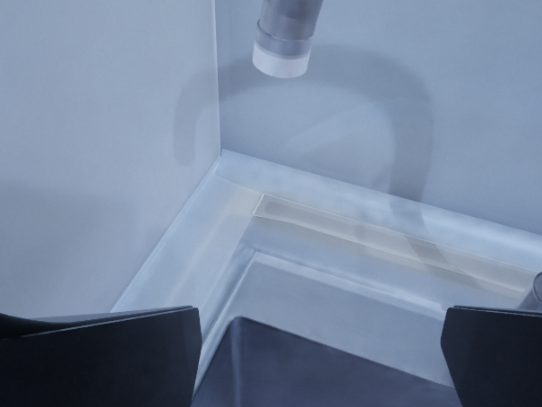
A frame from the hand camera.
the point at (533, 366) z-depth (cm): 7
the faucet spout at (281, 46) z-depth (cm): 19
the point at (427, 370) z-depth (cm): 40
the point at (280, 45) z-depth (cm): 19
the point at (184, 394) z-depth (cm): 10
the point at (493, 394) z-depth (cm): 9
